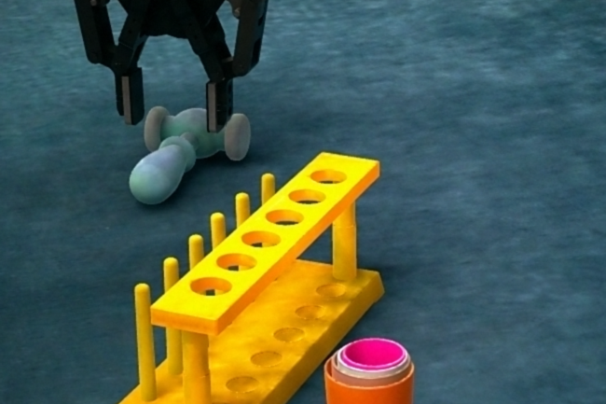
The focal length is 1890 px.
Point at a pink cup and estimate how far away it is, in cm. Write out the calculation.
Position in the image: (353, 354)
Edge pixels: (343, 354), (405, 354)
Span in the image = 405 - 343 = 62 px
Physical span ≈ 3.2 cm
Depth = focal length · physical span / span in the image = 1890 · 3.2 / 62 = 97.5 cm
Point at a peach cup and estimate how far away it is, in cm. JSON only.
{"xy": [404, 373], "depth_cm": 95.2}
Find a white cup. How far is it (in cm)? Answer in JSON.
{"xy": [377, 374], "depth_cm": 94.4}
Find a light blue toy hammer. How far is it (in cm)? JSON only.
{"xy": [170, 142], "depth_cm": 134.3}
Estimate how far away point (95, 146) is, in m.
1.41
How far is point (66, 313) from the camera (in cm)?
114.9
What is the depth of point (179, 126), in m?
1.37
